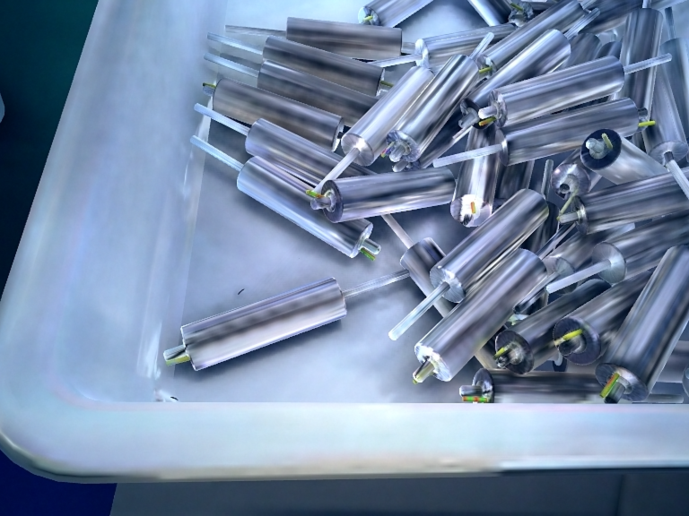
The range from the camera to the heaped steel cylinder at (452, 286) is 6.8 in.
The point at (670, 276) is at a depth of 6.0 in.
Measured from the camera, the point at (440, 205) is 8.6 in away.
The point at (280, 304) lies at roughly 7.0 in from the camera.
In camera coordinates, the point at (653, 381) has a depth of 5.5 in.
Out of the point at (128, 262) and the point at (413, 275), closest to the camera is the point at (128, 262).
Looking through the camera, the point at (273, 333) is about 6.9 in away.
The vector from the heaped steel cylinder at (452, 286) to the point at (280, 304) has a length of 2.2 in.
